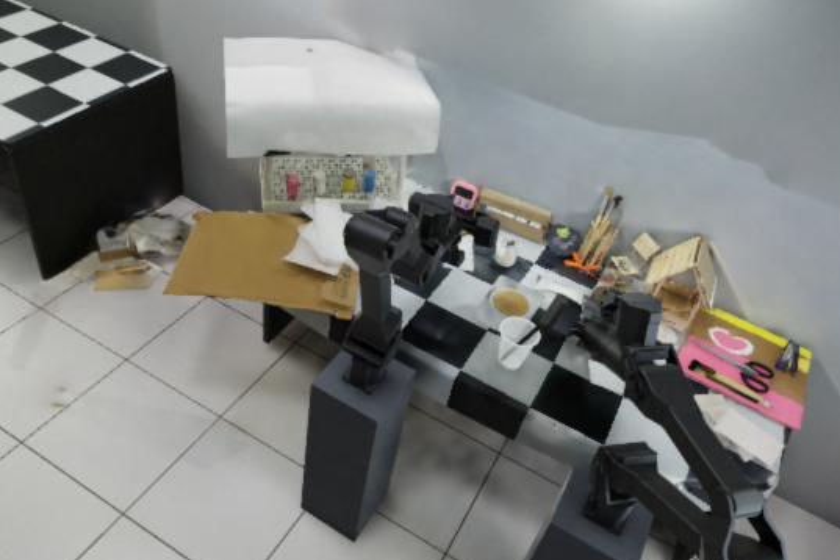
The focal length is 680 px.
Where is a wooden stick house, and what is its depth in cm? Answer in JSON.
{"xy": [670, 290], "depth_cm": 152.6}
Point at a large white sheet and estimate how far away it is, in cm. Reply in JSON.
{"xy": [307, 74], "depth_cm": 149.7}
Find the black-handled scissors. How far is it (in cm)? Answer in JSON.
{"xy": [748, 365], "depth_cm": 137.0}
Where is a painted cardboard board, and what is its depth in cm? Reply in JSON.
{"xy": [759, 341], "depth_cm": 144.0}
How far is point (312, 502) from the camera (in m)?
1.46
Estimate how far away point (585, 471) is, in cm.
115.5
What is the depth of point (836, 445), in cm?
154.0
